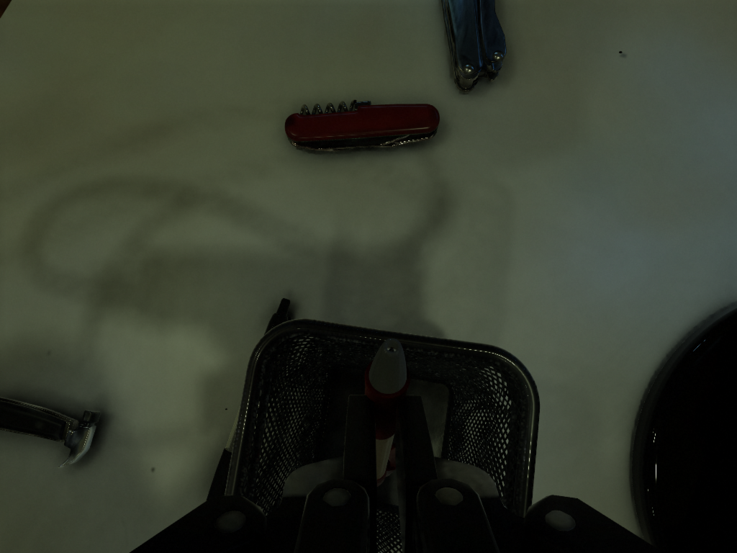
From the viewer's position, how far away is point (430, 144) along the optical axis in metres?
0.318

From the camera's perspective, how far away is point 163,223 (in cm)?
31.7

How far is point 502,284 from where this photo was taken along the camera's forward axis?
0.302 metres

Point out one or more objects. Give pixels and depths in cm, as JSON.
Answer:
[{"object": "red pocket knife", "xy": [378, 124], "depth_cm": 30.4}, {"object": "multitool", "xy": [481, 26], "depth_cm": 31.0}]

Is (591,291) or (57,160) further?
(57,160)

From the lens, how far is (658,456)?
0.880 ft

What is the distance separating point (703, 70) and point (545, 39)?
0.097 metres

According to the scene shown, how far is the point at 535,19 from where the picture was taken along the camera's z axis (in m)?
0.329

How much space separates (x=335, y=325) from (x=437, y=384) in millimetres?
118

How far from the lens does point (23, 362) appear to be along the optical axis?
30.7 centimetres

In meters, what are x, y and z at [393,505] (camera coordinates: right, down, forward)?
(0.013, 0.118, 0.269)

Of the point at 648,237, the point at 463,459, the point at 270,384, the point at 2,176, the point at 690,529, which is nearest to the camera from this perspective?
the point at 270,384

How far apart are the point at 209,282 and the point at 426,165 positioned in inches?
5.81

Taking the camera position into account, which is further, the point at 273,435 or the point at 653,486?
the point at 653,486

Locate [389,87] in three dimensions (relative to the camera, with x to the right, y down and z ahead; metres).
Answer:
(0.013, -0.118, 0.326)

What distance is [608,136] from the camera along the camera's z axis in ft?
1.031

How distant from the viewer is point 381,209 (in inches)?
12.32

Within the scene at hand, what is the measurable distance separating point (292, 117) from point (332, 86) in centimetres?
3.8
